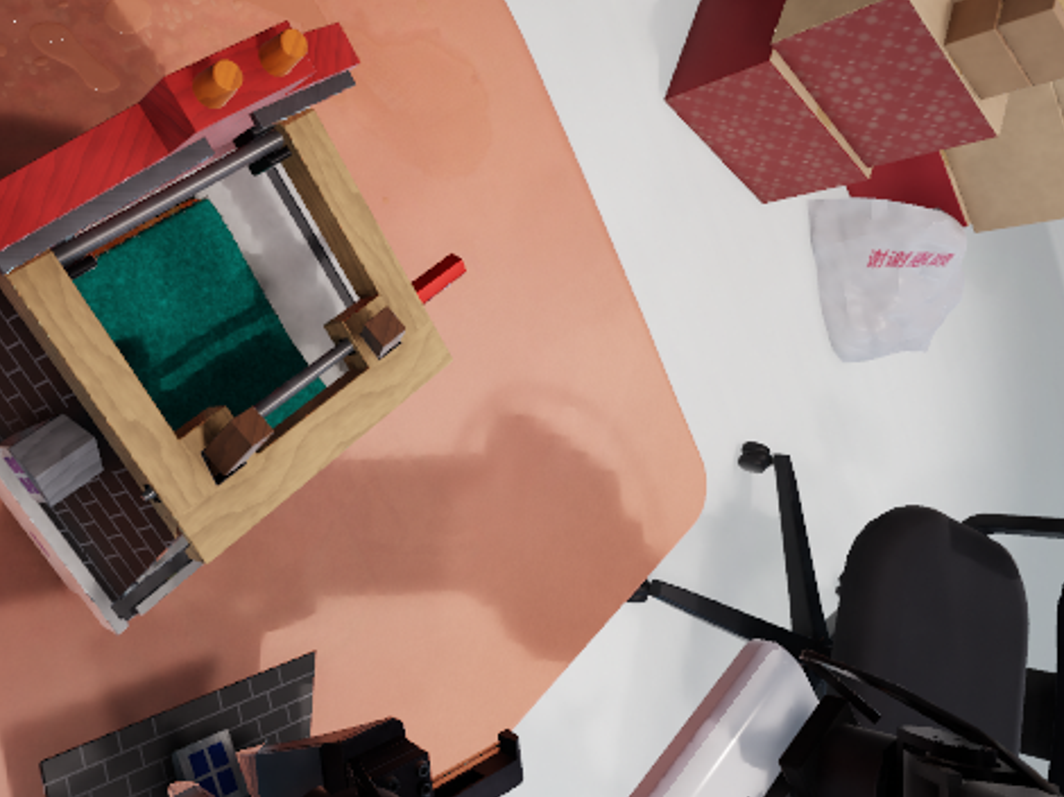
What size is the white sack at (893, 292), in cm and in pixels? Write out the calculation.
Actual span ≈ 34.9 cm
Edges: (884, 199), (899, 352)
Span in pixels = sqrt((899 - 884)^2 + (352 - 199)^2) = 154 px
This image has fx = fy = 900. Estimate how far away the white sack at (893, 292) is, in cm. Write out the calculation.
Depth = focal length * actual span / span in pixels = 900 * 34.9 / 154 = 204.0 cm
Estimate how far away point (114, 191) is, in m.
0.23
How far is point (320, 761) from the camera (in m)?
0.32
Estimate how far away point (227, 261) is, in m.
0.34
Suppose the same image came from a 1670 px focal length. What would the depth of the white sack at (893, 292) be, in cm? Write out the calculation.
Depth = focal length * actual span / span in pixels = 1670 * 34.9 / 154 = 378.5 cm
